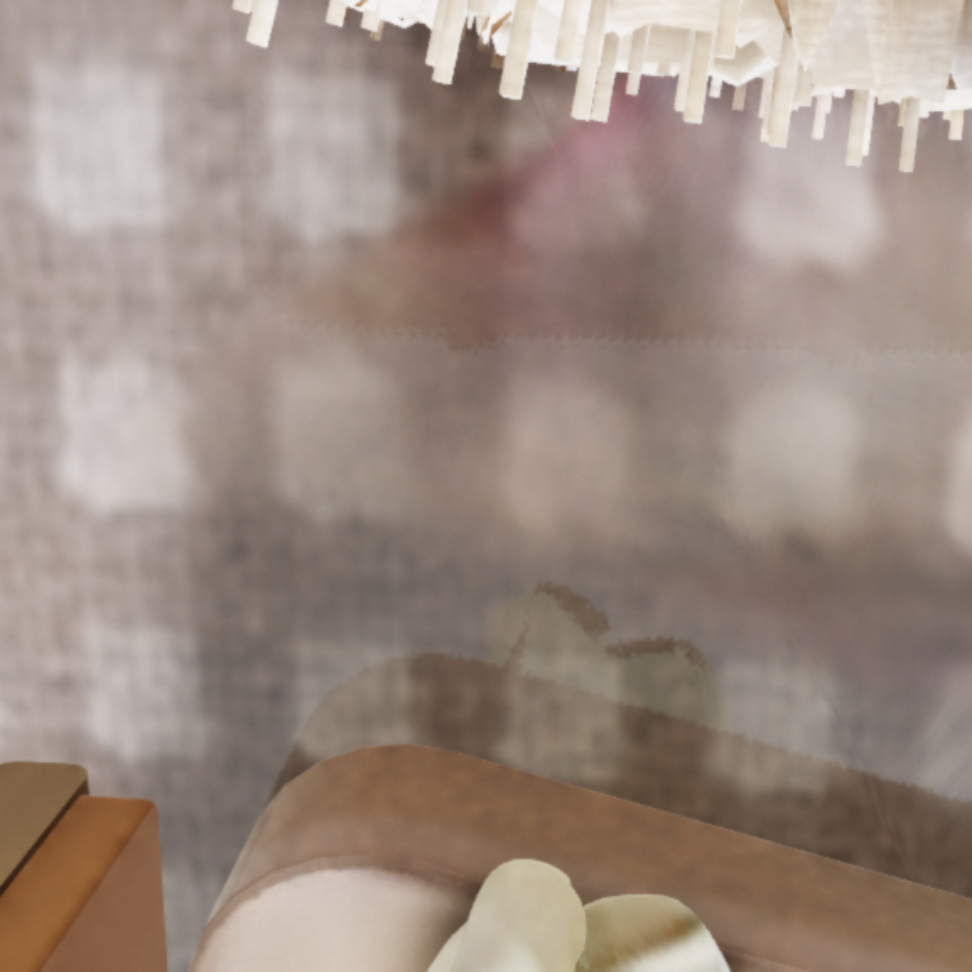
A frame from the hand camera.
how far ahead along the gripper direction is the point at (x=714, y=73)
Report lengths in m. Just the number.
0.030
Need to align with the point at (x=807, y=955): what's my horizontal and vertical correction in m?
right 0.013, then down 0.037
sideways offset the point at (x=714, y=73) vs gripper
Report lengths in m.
right 0.004
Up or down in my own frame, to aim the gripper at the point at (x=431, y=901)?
down
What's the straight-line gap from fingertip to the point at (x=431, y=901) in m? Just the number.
0.061
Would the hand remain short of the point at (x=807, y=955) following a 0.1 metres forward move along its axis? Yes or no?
no
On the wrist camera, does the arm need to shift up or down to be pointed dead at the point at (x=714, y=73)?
up
